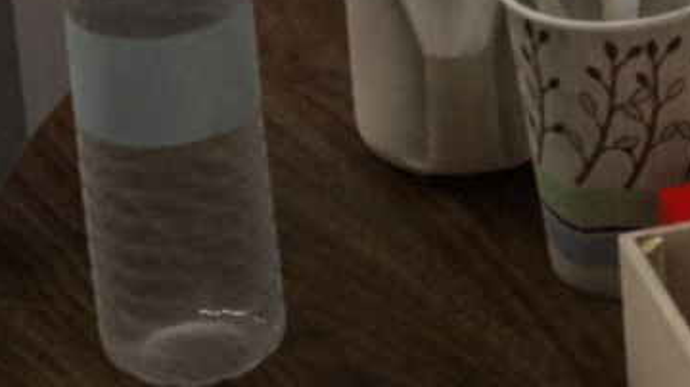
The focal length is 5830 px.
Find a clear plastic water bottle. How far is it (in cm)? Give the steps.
Location: (184, 242)
Edge pixels: (77, 137), (262, 119)
Size in pixels = √((262 − 77)² + (137 − 119)²) = 186 px
Actual size ≈ 6.4 cm
Distance from the camera = focal length × actual size ÷ size in pixels = 5830 × 6.4 ÷ 186 = 200.6 cm
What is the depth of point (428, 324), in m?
2.032
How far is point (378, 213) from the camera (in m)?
2.109
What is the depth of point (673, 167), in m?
2.009
